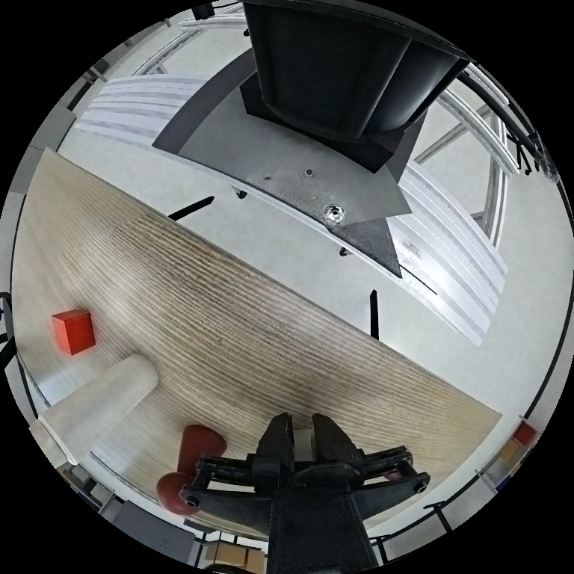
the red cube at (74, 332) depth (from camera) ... 9 centimetres
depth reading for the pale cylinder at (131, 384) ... 9 centimetres
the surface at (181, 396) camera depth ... 12 centimetres
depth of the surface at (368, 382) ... 12 centimetres
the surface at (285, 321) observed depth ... 11 centimetres
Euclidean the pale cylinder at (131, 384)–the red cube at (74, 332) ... 7 centimetres
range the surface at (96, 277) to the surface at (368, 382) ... 21 centimetres
